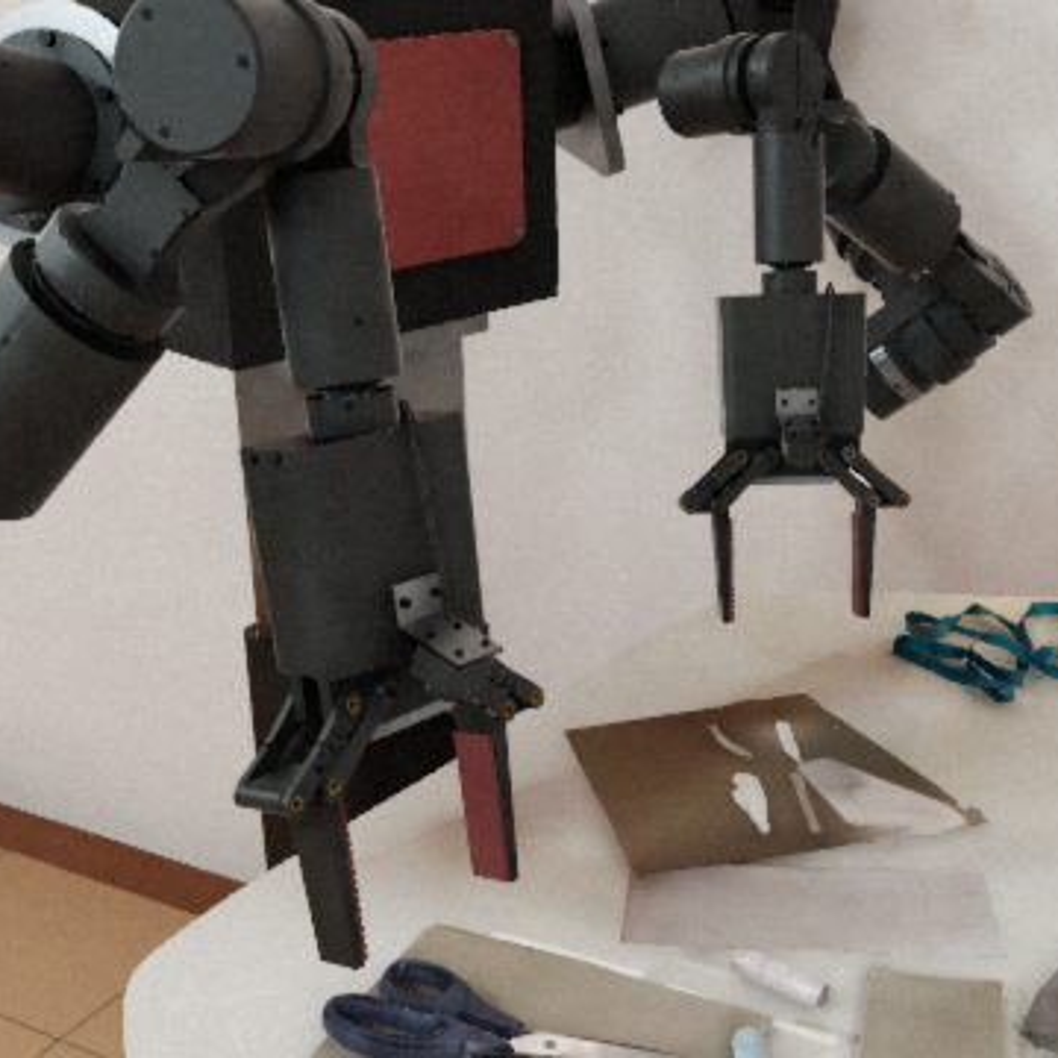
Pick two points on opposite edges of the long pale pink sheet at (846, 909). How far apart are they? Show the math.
True size ≈ 21.7 cm
Opposite edges: (626, 900), (995, 916)
Size in the image = √((995 - 626)² + (916 - 900)²) = 369 px
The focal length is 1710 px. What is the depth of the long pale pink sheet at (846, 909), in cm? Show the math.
Depth = focal length · true size / size in the image = 1710 · 21.7 / 369 = 100.6 cm
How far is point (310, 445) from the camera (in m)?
0.67
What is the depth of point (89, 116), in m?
1.09
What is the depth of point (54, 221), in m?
0.66
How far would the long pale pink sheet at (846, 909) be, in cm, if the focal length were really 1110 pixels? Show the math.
Depth = focal length · true size / size in the image = 1110 · 21.7 / 369 = 65.3 cm
